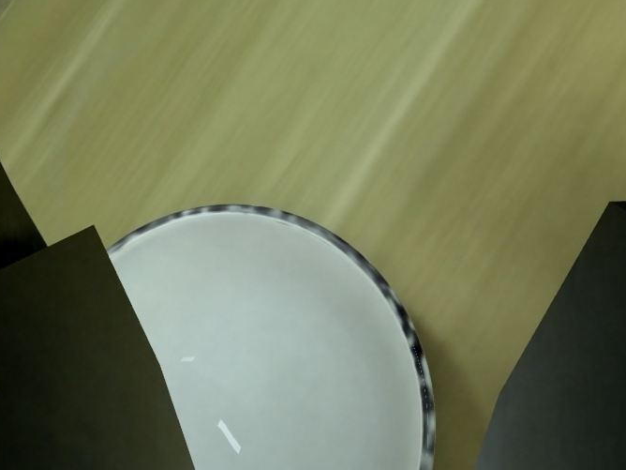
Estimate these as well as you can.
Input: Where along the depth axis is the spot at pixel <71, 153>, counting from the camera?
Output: 30.8 centimetres
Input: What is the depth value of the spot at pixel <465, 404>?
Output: 24.0 centimetres
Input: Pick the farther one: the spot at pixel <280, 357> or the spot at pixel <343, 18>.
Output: the spot at pixel <343, 18>
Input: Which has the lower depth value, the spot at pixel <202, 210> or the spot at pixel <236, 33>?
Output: the spot at pixel <202, 210>
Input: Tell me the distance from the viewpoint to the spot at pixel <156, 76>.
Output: 30.7 centimetres
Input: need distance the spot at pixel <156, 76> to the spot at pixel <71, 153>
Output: 4.5 centimetres
